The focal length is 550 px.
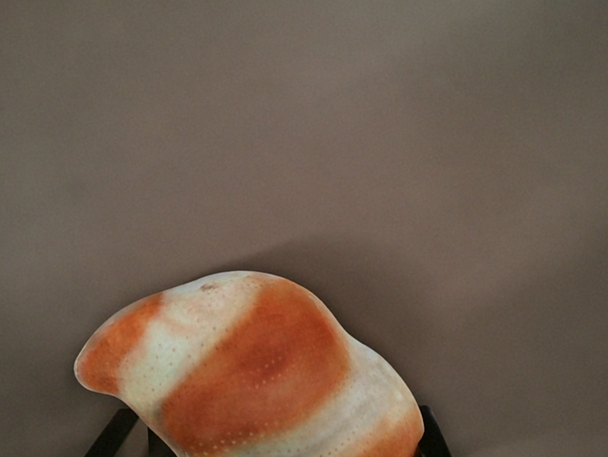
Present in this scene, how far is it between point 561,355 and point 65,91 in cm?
15.4

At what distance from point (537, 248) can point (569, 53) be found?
0.052 meters

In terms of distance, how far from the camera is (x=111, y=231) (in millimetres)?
152

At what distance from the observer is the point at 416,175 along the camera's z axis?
0.149m

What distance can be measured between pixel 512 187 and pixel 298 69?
66 millimetres

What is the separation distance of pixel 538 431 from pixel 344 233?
8.0 centimetres

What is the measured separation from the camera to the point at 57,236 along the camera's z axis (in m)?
0.152

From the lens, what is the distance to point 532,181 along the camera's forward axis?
0.149 metres

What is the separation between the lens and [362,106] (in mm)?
147

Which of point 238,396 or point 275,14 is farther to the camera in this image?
point 275,14

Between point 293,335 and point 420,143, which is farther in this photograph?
point 420,143

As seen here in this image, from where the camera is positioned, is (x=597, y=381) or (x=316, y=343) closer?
(x=316, y=343)

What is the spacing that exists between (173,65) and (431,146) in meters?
0.072

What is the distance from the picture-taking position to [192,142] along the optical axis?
0.486 feet

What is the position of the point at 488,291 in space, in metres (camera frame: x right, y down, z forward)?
(0.051, 0.018, 0.153)

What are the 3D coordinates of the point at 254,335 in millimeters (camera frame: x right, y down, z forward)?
(-11, 23, 117)

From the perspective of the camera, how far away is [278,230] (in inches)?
5.95

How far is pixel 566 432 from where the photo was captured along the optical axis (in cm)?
15.8

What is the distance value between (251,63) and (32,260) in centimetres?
8.1

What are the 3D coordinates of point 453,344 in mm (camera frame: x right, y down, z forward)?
(42, 32, 155)

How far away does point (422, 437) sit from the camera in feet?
0.430
